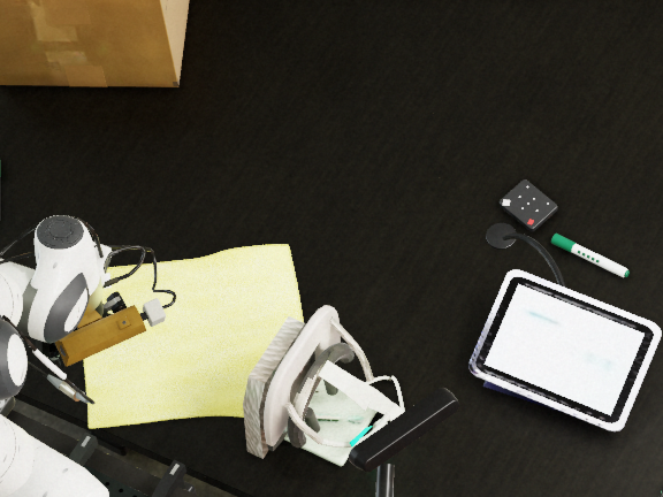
Can you tell if the tablet located at 572,337 is more than 700 cm away from the camera? (yes/no)
No
Estimate how far from the lens the green white marker located at 574,250 is. Roughly is fine.
Looks like 445 cm.
Taking the point at 423,428 as the closer one, how much farther is the point at 233,396? Roughly is fine.
By about 72 cm.
Tell me if the point at 116,138 is nearer to the camera than 1000 cm. (yes/no)
Yes
How far is the point at 276,162 from me, looking through this camera? Roughly is fine.
About 461 cm.
Between the tablet located at 572,337 and the point at 385,272, how far is it? Roughly is fine.
37 cm or so.
How far does the point at 5,231 lie from the point of view of this shot? Roughly is fine.
Maybe 458 cm.
